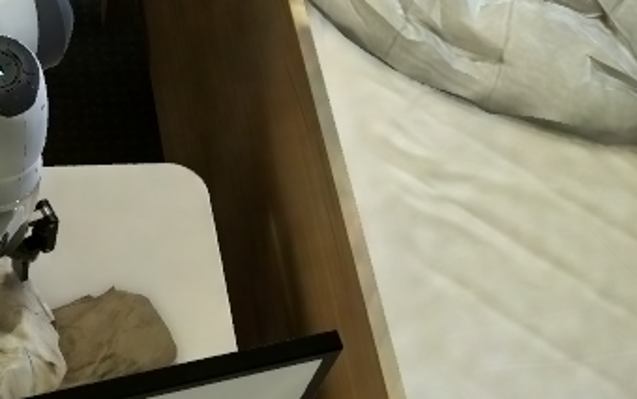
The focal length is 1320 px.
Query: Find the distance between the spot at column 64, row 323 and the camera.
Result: approx. 1.36 m
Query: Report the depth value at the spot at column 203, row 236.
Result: approx. 1.48 m
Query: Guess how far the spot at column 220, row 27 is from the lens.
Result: approx. 1.76 m
